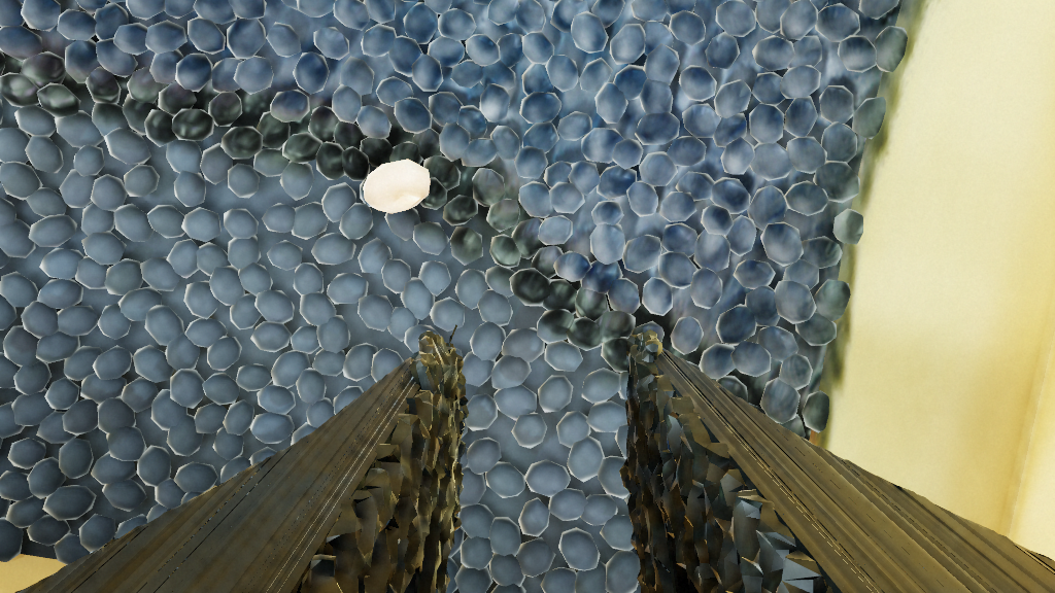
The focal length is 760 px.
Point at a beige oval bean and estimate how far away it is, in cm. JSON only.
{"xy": [397, 196], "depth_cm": 16.8}
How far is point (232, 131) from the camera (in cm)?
17.5
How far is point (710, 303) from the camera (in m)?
0.16
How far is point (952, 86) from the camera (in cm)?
13.8
